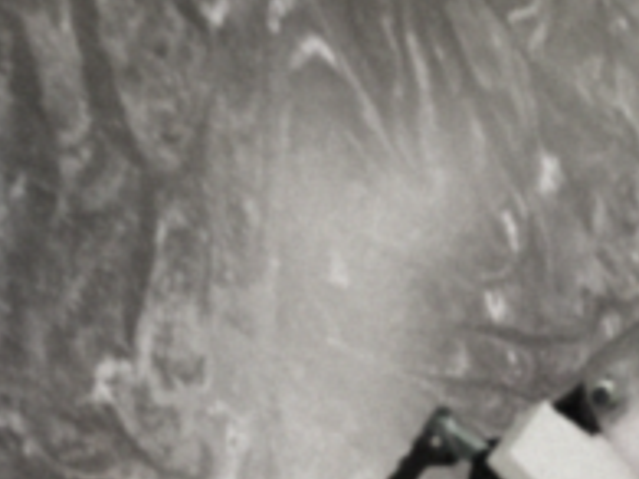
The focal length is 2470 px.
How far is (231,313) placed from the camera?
147.9cm

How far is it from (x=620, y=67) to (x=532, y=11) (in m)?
0.099

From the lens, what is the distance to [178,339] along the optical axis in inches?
56.32

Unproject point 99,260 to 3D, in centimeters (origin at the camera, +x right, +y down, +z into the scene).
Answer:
(-12.6, 1.2, 142.3)

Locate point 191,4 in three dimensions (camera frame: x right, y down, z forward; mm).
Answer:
(-85, -155, 1641)

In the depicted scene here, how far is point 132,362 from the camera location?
139.1 cm

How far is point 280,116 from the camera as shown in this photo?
5.369 feet

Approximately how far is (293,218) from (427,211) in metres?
0.145

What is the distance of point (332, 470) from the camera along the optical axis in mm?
1459

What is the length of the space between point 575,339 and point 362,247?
19.9cm

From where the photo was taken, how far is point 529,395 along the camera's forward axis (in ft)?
5.412

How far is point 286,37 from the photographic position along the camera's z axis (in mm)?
1697

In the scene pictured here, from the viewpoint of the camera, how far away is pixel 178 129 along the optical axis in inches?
61.02

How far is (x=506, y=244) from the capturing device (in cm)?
173.9

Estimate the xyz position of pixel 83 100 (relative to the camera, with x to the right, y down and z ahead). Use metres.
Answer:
(-0.143, -0.084, 1.500)
